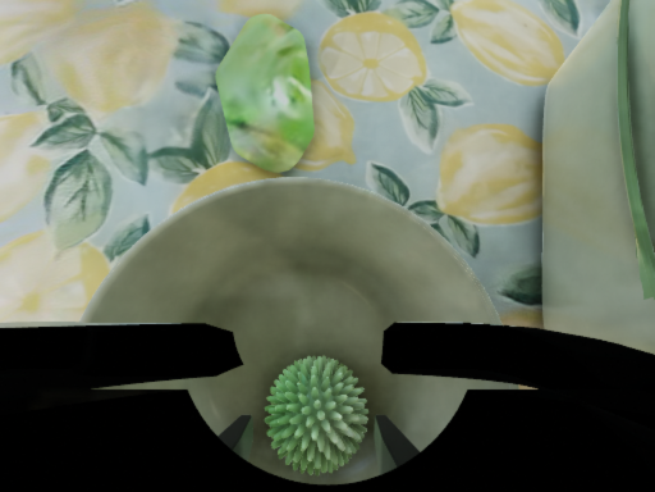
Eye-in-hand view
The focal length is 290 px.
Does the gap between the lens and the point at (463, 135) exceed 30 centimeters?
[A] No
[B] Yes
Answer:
A
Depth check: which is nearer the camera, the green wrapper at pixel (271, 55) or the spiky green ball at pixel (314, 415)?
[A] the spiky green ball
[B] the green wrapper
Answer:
A
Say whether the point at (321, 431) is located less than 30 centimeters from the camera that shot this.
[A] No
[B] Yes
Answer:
B
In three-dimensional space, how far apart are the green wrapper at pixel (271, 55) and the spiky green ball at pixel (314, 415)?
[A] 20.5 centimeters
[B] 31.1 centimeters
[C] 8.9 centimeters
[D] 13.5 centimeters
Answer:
A
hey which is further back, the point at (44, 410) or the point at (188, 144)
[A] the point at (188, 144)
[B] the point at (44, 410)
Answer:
A
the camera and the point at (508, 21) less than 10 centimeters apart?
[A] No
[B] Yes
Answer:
A
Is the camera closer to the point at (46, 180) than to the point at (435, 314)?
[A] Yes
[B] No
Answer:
B
